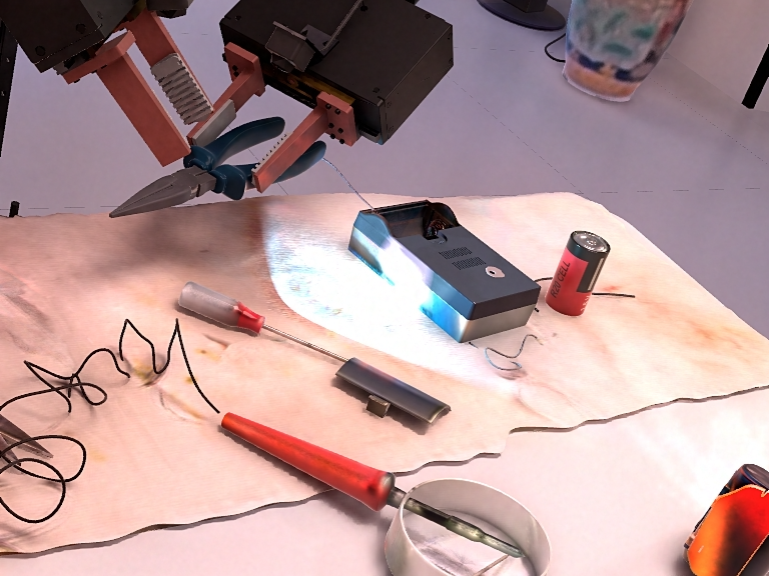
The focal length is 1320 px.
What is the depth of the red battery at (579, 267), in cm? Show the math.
Physical size ≈ 6.4 cm
Edge pixels: (560, 312), (594, 234)
Size in the image = √((594 - 560)² + (312 - 234)²) = 85 px
Distance = focal length × physical size / size in the image = 1320 × 6.4 / 85 = 99.4 cm
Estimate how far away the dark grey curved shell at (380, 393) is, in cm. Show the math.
Physical size ≈ 6.9 cm
Edge pixels: (337, 371), (433, 420)
Size in the image = √((433 - 337)² + (420 - 371)²) = 108 px
Distance = focal length × physical size / size in the image = 1320 × 6.9 / 108 = 84.3 cm
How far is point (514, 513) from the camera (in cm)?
75.1
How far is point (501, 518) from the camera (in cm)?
75.8
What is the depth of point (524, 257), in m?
1.056
